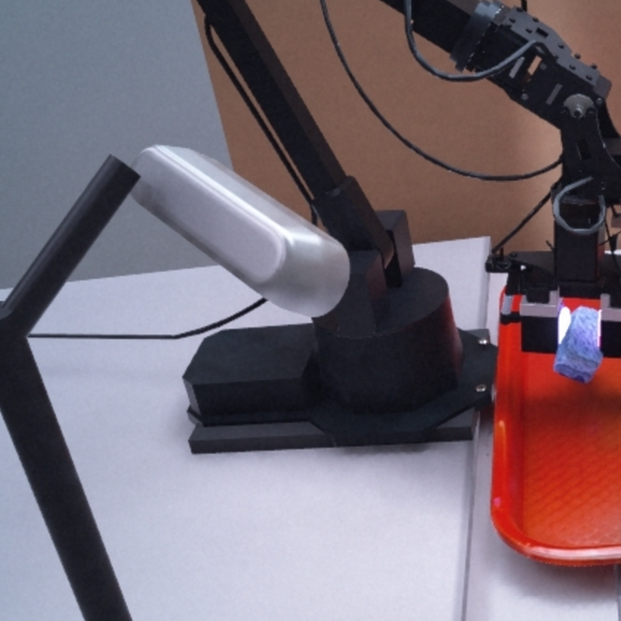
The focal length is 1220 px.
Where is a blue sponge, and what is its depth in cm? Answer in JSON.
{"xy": [577, 351], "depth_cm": 82.9}
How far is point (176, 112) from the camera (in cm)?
239.9
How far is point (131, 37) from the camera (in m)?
2.33
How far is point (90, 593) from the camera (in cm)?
42.7
